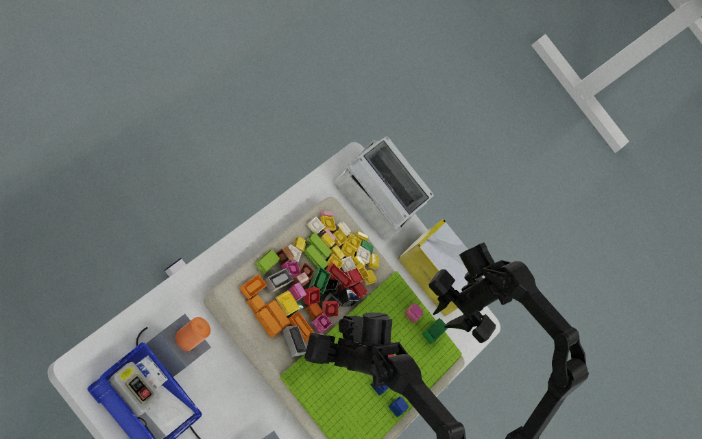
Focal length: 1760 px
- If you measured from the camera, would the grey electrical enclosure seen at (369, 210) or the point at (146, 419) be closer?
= point at (146, 419)
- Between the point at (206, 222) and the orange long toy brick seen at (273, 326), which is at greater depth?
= point at (206, 222)
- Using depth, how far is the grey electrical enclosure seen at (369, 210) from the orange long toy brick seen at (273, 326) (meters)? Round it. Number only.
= 0.5
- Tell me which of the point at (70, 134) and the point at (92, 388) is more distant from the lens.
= point at (70, 134)
